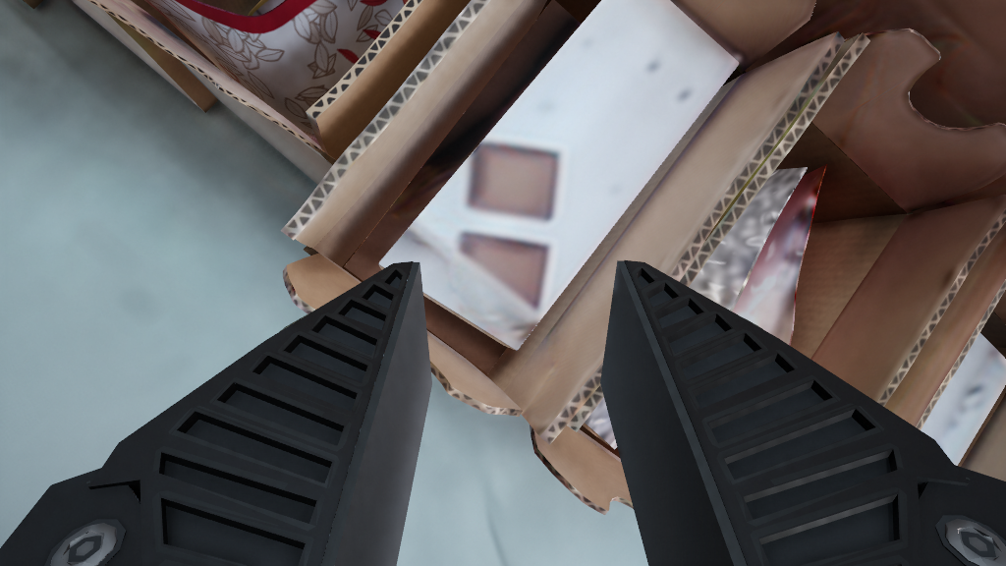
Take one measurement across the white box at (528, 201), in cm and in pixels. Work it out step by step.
Actual size: about 18.4 cm
Opposite edges: (445, 309), (679, 8)
Size in pixels = sqrt((679 - 445)^2 + (309 - 8)^2) = 381 px
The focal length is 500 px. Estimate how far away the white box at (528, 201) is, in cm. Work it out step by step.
Depth = focal length * actual size / size in pixels = 500 * 18.4 / 381 = 24.1 cm
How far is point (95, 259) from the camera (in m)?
0.323
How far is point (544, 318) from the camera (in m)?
0.257
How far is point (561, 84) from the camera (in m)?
0.233
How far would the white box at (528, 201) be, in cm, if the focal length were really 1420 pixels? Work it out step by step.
Depth = focal length * actual size / size in pixels = 1420 * 18.4 / 381 = 68.6 cm
